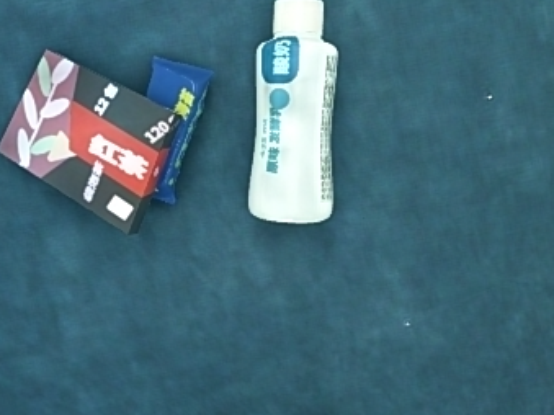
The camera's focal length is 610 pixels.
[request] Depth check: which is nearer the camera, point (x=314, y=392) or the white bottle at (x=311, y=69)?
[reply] The white bottle at (x=311, y=69)
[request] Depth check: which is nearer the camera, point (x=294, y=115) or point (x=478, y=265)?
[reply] Point (x=294, y=115)
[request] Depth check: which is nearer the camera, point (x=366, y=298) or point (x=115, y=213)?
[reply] Point (x=115, y=213)
